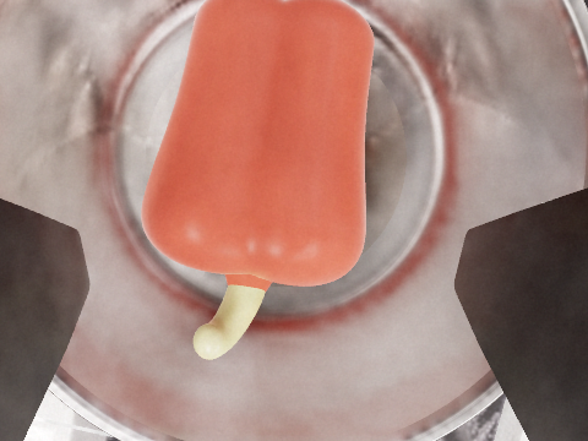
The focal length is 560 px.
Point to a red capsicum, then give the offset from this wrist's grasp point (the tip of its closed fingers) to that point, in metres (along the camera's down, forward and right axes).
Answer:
(282,71), offset (-0.034, 0.016, 0.001)

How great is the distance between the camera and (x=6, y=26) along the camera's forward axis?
0.333ft

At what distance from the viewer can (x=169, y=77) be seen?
0.468 ft

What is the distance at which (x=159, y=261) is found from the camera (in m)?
0.149

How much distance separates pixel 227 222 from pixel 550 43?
0.067m

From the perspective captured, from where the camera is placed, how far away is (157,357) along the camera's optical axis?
0.130 m

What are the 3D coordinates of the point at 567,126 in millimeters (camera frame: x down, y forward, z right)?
(-17, 108, 51)

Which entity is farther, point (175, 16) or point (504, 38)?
point (175, 16)

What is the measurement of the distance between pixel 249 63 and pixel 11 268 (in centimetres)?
6.0

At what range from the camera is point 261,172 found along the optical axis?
0.341 ft

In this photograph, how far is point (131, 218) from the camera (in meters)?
0.147

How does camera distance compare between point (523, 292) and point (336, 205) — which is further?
point (336, 205)

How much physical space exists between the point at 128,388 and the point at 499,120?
10.0cm

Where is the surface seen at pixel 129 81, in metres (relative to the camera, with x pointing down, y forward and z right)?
(-0.036, 0.142, -0.042)

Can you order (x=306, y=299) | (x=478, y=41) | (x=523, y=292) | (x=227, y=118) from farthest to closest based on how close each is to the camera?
(x=306, y=299) > (x=478, y=41) > (x=227, y=118) > (x=523, y=292)

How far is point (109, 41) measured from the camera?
0.133 m

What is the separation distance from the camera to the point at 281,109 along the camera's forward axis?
0.345ft

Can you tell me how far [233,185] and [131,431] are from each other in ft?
0.166
